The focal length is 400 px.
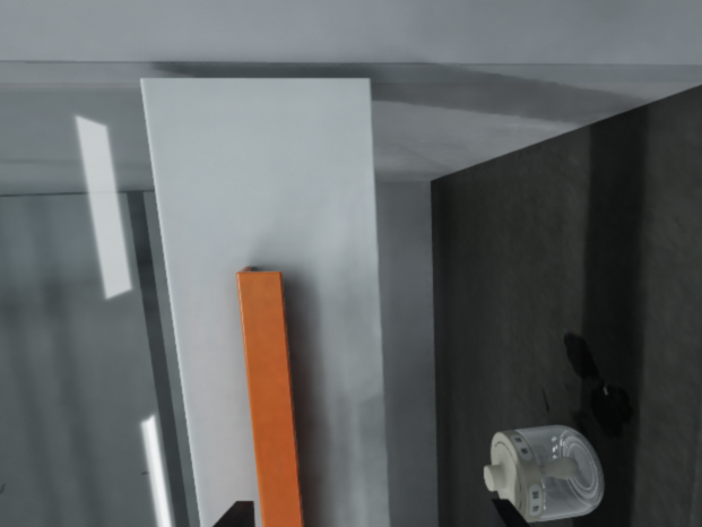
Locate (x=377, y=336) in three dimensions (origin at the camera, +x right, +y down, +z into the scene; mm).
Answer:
(14, 39, 208)

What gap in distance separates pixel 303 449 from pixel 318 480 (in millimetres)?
20

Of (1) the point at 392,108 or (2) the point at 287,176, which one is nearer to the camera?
(2) the point at 287,176

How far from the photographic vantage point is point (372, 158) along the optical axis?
0.197 m

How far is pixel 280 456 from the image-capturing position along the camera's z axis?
18.7 centimetres

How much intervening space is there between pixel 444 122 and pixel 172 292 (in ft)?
0.791

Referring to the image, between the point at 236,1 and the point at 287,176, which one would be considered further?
the point at 287,176

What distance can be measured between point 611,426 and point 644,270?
14.6 cm

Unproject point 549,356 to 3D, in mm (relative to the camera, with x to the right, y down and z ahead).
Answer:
(223, 105, 427)

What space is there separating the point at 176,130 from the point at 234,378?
0.397 ft

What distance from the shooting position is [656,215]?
27.3cm

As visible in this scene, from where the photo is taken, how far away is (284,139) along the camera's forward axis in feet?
0.637

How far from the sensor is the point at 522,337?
491 mm

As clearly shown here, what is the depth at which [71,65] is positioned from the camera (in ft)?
0.632

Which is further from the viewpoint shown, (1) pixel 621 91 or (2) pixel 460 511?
(2) pixel 460 511

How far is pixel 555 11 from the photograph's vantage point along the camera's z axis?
0.571 feet

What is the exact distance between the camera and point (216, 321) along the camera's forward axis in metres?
0.203
